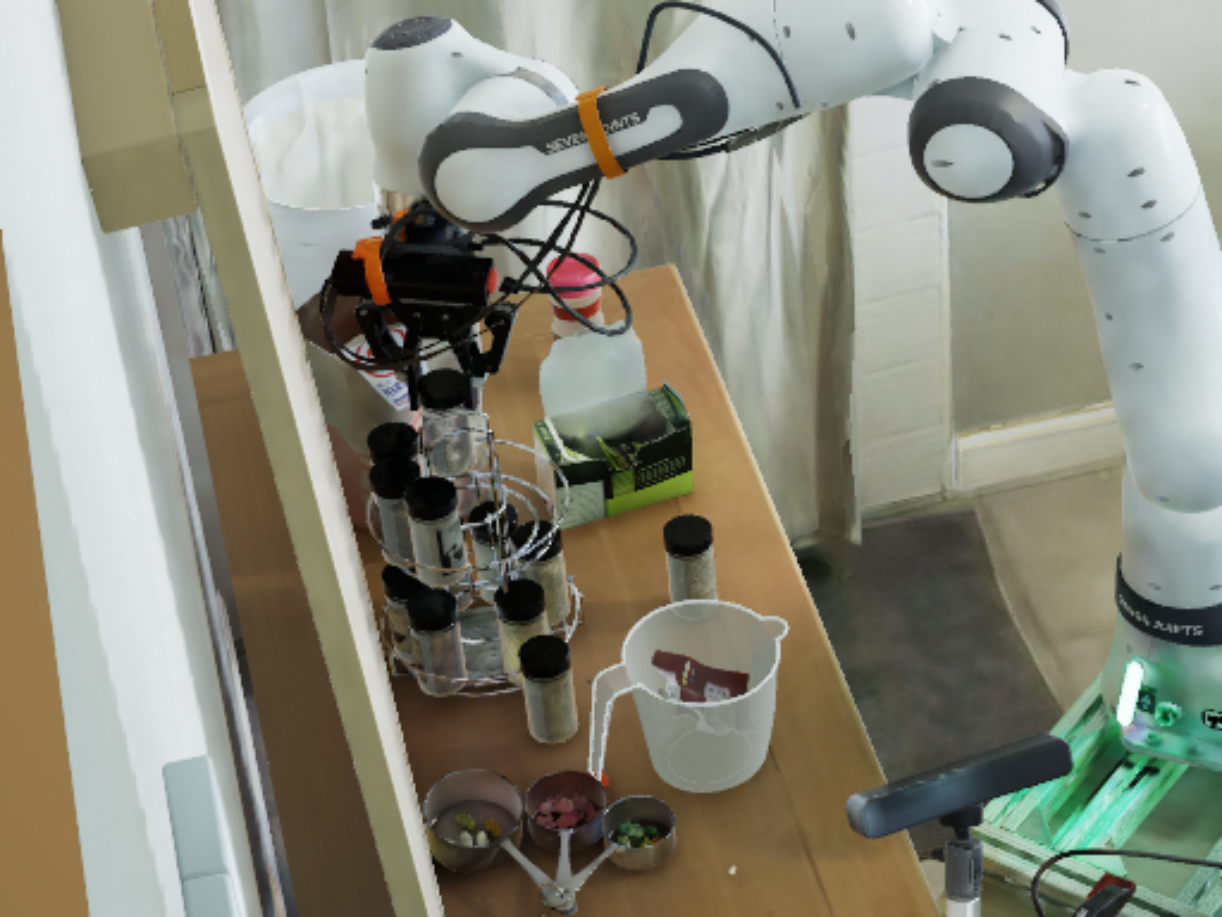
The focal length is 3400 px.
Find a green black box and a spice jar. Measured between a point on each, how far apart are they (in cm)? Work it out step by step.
Green black box: pixel (605, 380), depth ≈ 317.0 cm
Spice jar: pixel (437, 607), depth ≈ 294.0 cm
Gap across the image ≈ 24.8 cm
Depth gap = 317.0 - 294.0 = 23.0 cm
Total distance = √(gap across the image² + depth gap²) = √(24.8² + 23.0²) = 33.8 cm
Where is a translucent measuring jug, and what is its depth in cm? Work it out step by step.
Pixel: (721, 641)
Opposite edges: (673, 785), (697, 599)
Size in the image = √((697 - 673)² + (785 - 599)²) = 188 px
True size ≈ 15.9 cm
Depth = focal length · true size / size in the image = 3400 · 15.9 / 188 = 287.6 cm
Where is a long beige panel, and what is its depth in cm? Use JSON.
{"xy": [146, 132], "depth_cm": 176.2}
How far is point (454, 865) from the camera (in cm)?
282.5
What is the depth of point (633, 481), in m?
3.157
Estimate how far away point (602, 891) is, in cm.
280.3
